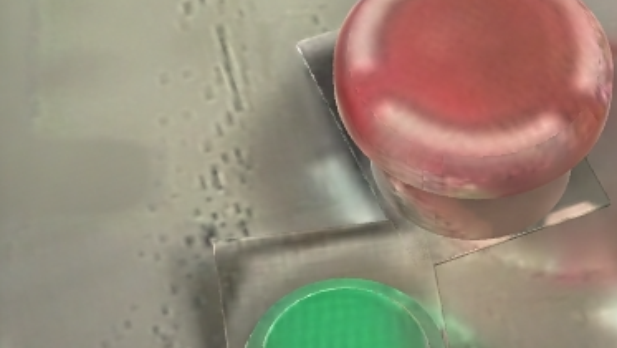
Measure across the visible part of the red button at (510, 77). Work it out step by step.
Actual span ≈ 4.0 cm
Edges: (334, 77), (613, 77)
Span in pixels = 613 − 334 = 279 px
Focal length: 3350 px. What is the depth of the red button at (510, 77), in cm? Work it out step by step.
Distance from the camera = focal length × actual span ÷ span in pixels = 3350 × 4.0 ÷ 279 = 48.0 cm
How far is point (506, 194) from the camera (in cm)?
46.9
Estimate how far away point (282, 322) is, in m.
0.464
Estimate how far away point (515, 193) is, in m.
0.469
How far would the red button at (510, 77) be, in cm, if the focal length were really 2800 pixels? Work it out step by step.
Distance from the camera = focal length × actual span ÷ span in pixels = 2800 × 4.0 ÷ 279 = 40.1 cm
